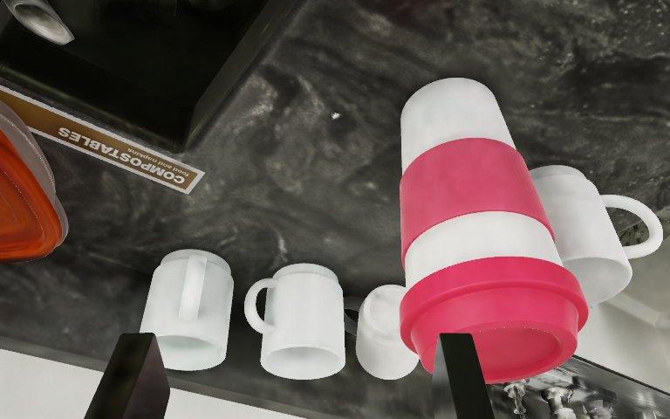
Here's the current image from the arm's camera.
(1) By how much should the gripper move forward to bring its tips level with the white mug at pixel (317, 295), in inches? No need to be exact.
Solution: 11 in along the approach axis.
(2) By how much should the gripper move forward to bring its tips level with the food tub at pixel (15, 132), in inches? No need to be exact.
Solution: 9 in along the approach axis.
(3) By how much should the gripper move forward to bring its tips level with the small red lid at pixel (489, 301), in inches? No need to be exact.
Solution: 4 in along the approach axis.
(4) By how much should the gripper move forward to bring its tips level with the surface at (284, 176), in inches? No need to be exact.
Solution: 11 in along the approach axis.
(5) By how much should the gripper move forward to bring its tips level with the surface at (235, 135), in inches? No need to be exact.
Solution: 11 in along the approach axis.
(6) By how much should the gripper move forward to bring its tips level with the surface at (190, 148), in inches? No need to be exact.
Solution: 11 in along the approach axis.
(7) lateral delta fingertips to the food tub
Measure in inches. No need to be exact.
Solution: 7 in to the left, roughly.
